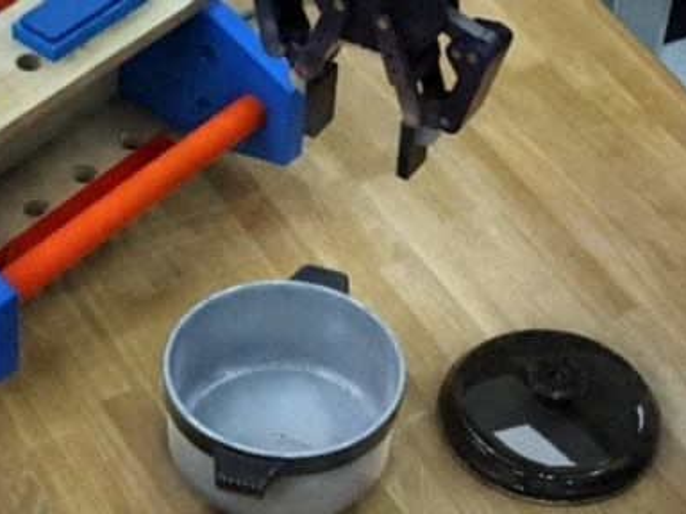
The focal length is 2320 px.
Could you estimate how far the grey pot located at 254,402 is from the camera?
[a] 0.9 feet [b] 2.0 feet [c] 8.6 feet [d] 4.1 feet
d
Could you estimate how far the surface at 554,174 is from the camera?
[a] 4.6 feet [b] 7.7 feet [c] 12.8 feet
a
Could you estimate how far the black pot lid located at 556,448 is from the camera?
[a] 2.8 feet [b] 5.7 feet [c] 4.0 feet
c
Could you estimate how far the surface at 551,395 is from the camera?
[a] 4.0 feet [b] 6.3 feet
a
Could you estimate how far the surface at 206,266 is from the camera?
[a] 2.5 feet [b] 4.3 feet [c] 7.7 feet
b
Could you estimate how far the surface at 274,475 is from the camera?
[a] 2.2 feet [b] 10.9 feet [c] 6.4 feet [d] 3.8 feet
d
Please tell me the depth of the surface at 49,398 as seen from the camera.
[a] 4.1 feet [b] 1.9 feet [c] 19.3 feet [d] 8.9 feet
a
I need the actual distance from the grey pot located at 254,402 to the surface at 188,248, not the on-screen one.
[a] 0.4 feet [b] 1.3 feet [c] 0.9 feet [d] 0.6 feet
a
